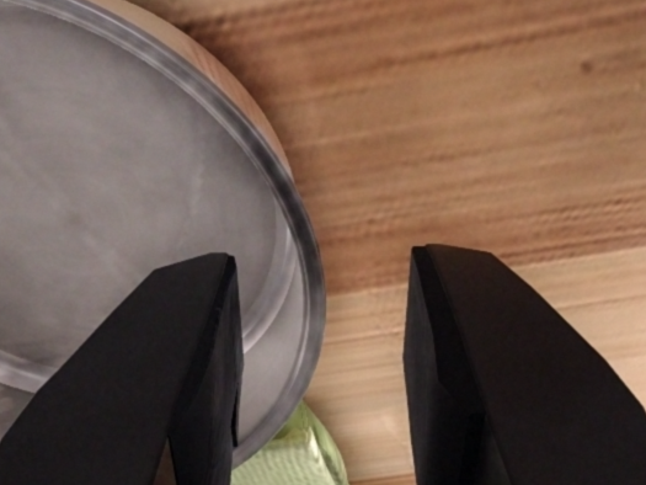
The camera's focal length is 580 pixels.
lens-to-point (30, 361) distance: 13.3 centimetres.
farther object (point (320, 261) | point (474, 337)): Point (320, 261).
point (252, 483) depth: 14.4 centimetres.
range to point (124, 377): 6.1 centimetres.
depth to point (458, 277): 7.4 centimetres.
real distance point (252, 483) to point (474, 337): 10.0 centimetres.
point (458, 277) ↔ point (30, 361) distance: 10.4 centimetres.
